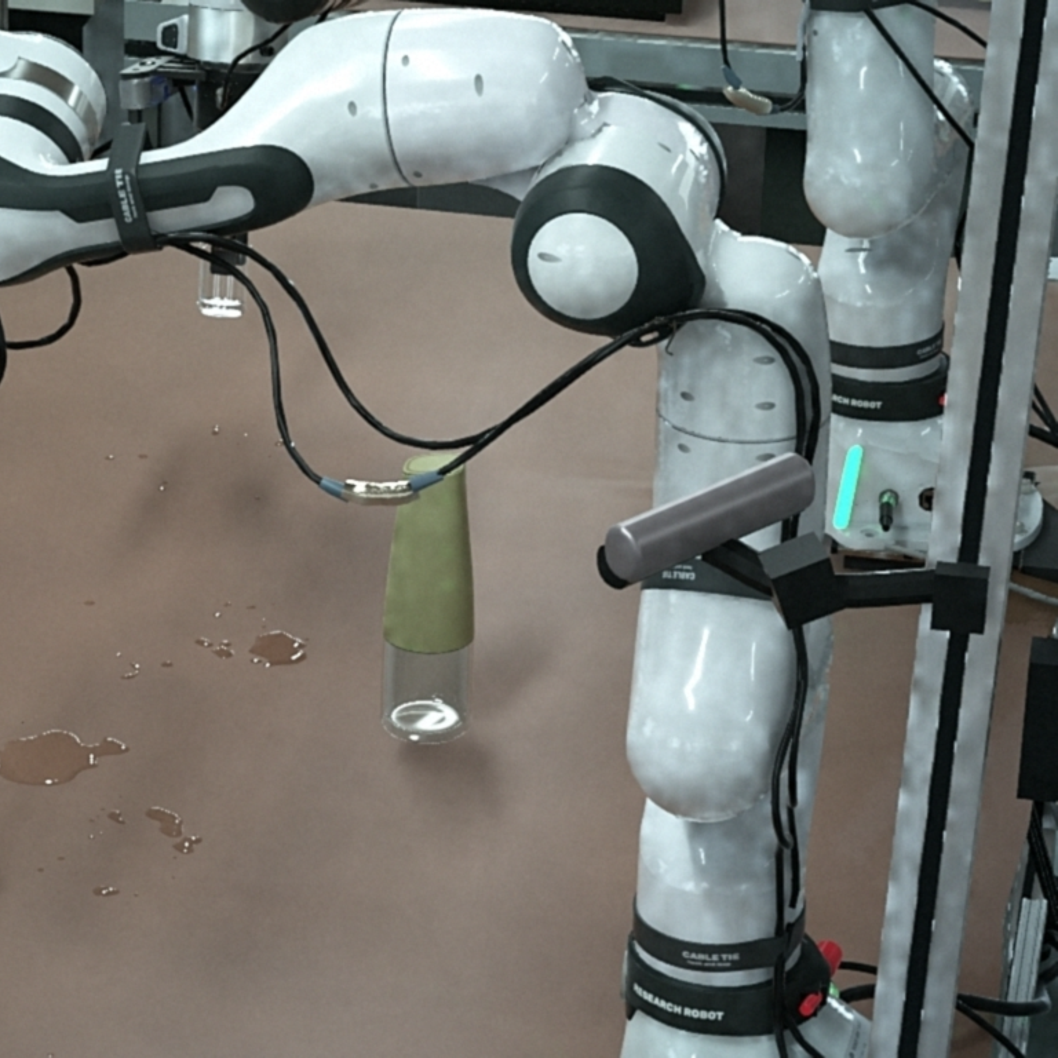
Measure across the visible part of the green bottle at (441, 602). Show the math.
Actual size ≈ 7.0 cm
Endpoints: (384, 601), (473, 604)
Size in the image = √((473 - 384)² + (604 - 601)²) = 89 px
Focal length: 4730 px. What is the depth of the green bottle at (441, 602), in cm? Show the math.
Depth = focal length · actual size / size in the image = 4730 · 7.0 / 89 = 372.0 cm
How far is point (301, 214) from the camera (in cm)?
481.9
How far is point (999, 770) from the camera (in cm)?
373.3
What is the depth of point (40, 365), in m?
4.441
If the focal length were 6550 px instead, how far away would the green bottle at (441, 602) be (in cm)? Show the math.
Depth = focal length · actual size / size in the image = 6550 · 7.0 / 89 = 515.2 cm
